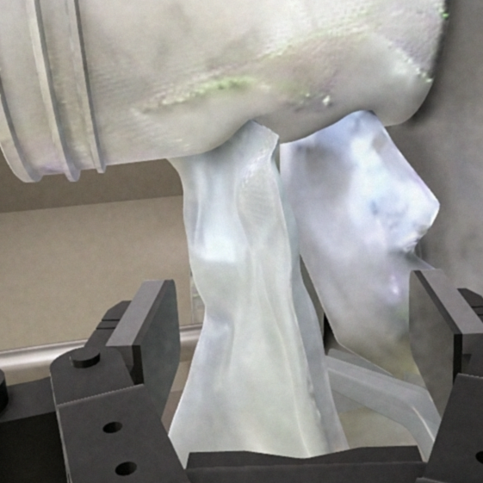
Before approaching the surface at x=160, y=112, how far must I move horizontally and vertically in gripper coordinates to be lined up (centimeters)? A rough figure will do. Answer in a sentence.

To center the surface at x=160, y=112 on the tool axis, the gripper moves 4 centimetres left and 4 centimetres up.

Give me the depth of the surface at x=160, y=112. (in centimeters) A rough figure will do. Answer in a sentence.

It's about 22 centimetres away.

